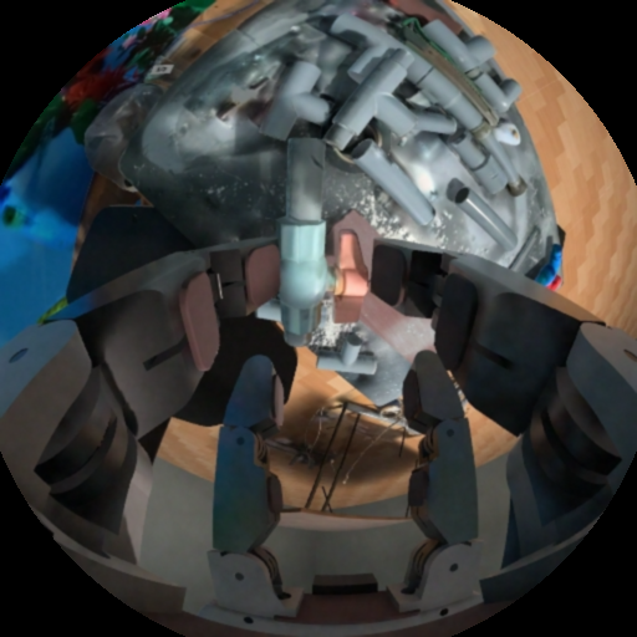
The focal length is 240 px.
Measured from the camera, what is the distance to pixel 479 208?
7.43 inches

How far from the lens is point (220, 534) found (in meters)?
0.079

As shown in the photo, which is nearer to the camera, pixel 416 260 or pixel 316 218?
pixel 416 260

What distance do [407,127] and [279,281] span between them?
0.545 feet

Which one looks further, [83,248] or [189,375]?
[83,248]

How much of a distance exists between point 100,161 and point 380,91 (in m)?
0.573

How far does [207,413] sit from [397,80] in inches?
27.20

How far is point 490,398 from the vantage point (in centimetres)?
5.1

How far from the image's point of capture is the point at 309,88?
140mm

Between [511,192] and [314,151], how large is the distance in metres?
0.240

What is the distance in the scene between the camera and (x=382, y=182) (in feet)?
0.574

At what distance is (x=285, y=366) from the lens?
408mm

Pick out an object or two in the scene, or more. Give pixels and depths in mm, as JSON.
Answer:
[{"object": "pale blue-green valve", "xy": [300, 268], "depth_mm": 129}, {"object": "grey tee pipe fitting", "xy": [351, 361], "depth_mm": 318}, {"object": "long grey pipe", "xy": [378, 164], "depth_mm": 159}]

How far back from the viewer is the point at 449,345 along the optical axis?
67mm

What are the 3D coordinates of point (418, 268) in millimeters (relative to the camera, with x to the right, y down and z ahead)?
(46, -23, 101)

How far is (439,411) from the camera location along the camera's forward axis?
122mm

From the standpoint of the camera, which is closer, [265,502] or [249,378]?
[265,502]

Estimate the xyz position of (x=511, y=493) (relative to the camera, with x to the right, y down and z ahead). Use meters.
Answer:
(0.043, 0.039, 0.029)
